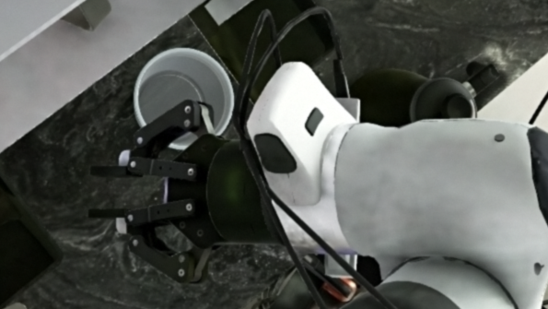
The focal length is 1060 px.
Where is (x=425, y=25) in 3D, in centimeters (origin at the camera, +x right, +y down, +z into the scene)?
(19.6, -16.8, 140.5)

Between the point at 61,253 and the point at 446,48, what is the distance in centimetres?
56.5

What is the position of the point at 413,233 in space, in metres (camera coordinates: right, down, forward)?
(0.085, 0.048, 0.653)

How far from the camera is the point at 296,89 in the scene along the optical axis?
26.76 inches

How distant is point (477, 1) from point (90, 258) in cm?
61.4

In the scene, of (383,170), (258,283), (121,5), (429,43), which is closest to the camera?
(383,170)

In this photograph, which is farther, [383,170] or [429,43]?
[429,43]

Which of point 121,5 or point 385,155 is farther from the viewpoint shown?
point 121,5

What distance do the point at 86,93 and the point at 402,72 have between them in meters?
0.387

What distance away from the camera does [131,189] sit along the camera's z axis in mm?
1264

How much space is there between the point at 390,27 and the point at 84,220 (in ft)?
1.541

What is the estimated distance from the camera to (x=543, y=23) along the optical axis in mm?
1460

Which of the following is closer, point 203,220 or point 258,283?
point 203,220

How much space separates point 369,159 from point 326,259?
0.141 metres

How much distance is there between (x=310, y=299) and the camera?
1.455 meters

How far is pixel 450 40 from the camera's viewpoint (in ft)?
4.641

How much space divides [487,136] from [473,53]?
80.7 cm

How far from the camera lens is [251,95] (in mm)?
1985

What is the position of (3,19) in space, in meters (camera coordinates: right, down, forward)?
(-0.109, -0.054, 0.424)

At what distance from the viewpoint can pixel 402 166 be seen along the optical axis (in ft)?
2.130

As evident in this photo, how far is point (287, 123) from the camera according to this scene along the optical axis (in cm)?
66.6

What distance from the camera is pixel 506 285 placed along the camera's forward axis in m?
0.661

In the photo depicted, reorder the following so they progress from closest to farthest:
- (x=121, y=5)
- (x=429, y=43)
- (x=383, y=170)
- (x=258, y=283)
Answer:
1. (x=383, y=170)
2. (x=121, y=5)
3. (x=258, y=283)
4. (x=429, y=43)
